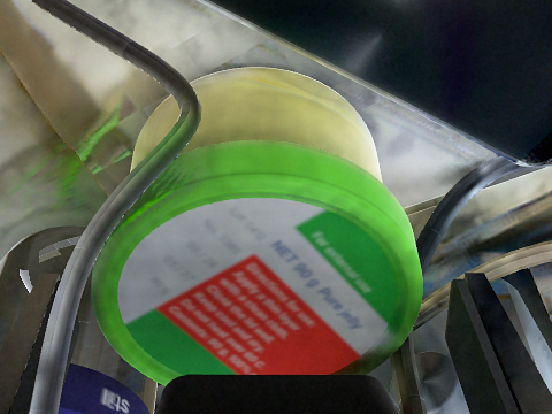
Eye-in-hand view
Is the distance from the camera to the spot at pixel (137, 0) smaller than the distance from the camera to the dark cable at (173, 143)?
No
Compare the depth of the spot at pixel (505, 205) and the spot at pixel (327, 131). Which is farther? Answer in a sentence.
Comparing how far the spot at pixel (505, 205) and the spot at pixel (327, 131) are from the camera, the farther is the spot at pixel (505, 205).
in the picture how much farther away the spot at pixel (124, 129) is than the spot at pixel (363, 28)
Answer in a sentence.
The distance from the camera to the spot at pixel (124, 129) exceeds that to the spot at pixel (363, 28) by 1.2 inches.
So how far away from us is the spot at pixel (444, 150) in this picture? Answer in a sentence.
The range from the camera to the spot at pixel (444, 150) is 7.8 inches.
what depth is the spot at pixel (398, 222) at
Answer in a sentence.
In this image, the depth of the spot at pixel (398, 222) is roughly 5.9 inches.
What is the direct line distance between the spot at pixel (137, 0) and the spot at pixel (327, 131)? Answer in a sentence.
Measured in 3D, the distance from the spot at pixel (137, 0) to the spot at pixel (327, 131) is 2.0 inches.
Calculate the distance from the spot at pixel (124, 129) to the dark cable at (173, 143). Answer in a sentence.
As the crow flies, the spot at pixel (124, 129) to the dark cable at (173, 143) is 2.9 inches.
